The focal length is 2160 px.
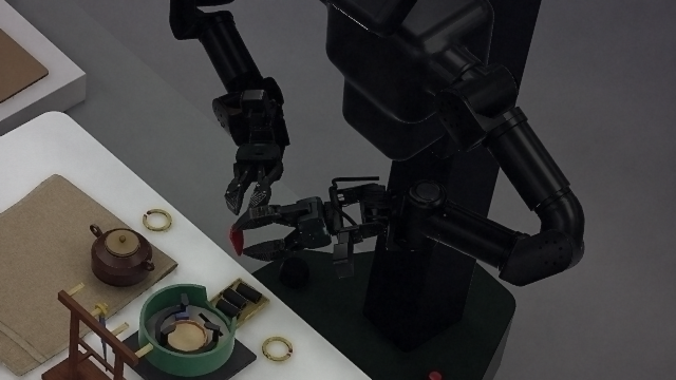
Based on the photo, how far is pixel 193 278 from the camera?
13.593 ft

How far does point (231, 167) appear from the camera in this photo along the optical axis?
5.447 m

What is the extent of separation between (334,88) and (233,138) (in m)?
1.563

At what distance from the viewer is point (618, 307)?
5.269 metres

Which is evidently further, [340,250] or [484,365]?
[484,365]

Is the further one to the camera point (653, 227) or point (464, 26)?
point (653, 227)

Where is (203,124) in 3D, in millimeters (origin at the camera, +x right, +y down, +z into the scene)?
(-345, -169, 5540)

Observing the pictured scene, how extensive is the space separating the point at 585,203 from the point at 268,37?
38.31 inches

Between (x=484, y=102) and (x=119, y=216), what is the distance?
2.778 ft

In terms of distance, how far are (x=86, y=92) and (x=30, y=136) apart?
1225mm

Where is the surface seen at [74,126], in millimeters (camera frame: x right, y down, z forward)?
(-536, -130, 4390)

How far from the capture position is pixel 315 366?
402.6 cm

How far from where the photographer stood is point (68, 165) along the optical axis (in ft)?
14.147

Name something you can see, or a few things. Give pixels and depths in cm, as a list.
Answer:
- red plate [236,238]: 387.9 cm
- peg stand [73,366]: 388.3 cm
- trivet [165,333]: 389.7 cm
- charcoal [237,297]: 408.6 cm
- kettle [118,259]: 405.5 cm
- tray [264,302]: 411.4 cm

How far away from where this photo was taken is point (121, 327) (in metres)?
3.755

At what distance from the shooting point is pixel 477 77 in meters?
3.798

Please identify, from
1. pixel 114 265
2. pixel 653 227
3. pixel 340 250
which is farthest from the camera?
pixel 653 227

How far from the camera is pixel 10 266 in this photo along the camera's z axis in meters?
4.095
